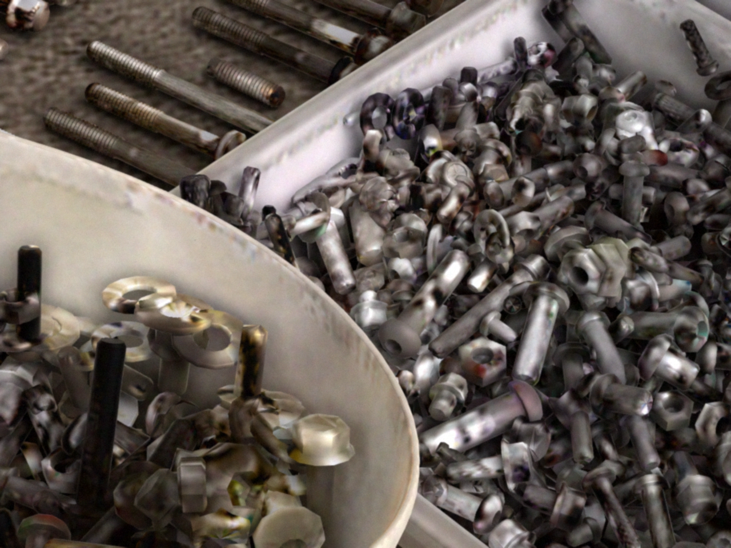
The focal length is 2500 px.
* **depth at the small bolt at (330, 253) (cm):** 51.2
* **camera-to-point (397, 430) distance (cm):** 41.3
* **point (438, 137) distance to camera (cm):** 52.9
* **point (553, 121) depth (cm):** 53.4
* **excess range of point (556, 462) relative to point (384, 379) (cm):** 6.6
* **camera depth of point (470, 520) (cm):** 48.0
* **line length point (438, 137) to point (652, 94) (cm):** 5.3
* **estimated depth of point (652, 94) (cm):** 54.9
